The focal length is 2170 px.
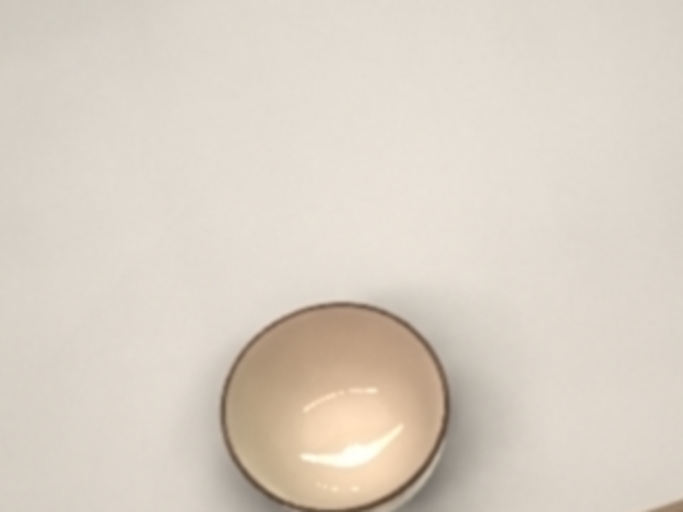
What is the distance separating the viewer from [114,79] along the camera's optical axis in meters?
1.273

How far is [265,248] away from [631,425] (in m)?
0.228

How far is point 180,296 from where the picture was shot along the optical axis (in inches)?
47.59

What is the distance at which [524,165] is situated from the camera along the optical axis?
1.203 m

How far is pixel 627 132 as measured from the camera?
1199 mm

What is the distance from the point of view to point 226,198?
122.8 centimetres

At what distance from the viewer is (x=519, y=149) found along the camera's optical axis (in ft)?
3.959

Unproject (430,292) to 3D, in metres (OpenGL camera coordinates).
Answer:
(0.048, -0.020, -1.182)

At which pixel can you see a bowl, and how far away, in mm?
[314,386], 1159 mm

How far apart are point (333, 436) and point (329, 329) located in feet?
0.198

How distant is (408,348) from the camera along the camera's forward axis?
44.24 inches

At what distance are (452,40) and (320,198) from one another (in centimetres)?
12.0

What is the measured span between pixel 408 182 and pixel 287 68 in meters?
0.105

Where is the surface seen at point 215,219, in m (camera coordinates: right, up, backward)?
(-0.071, 0.020, -1.224)

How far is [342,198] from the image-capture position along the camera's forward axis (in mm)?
1215
